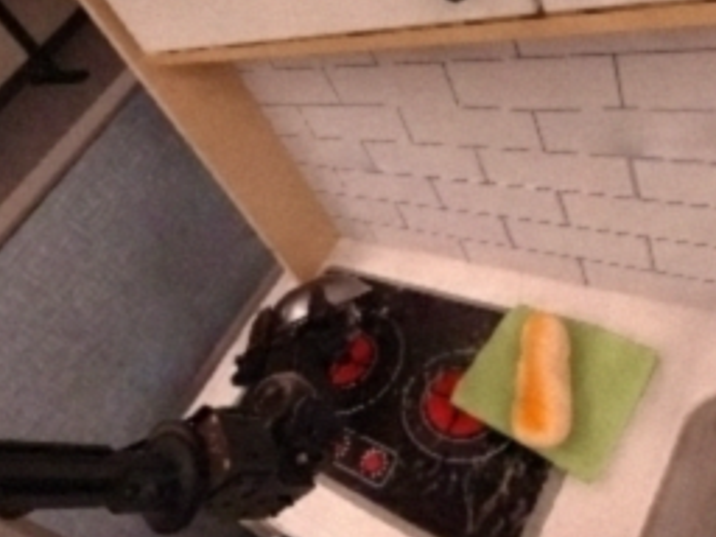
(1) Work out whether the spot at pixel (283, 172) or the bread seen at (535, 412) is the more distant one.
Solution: spot at pixel (283, 172)
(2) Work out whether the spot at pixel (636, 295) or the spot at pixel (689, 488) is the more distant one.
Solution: spot at pixel (636, 295)
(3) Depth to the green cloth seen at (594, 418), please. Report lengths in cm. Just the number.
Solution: 46.7
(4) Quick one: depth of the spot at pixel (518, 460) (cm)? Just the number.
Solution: 47.1
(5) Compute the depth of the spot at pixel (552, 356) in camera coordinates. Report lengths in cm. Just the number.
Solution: 47.5
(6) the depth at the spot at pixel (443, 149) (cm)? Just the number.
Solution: 48.3
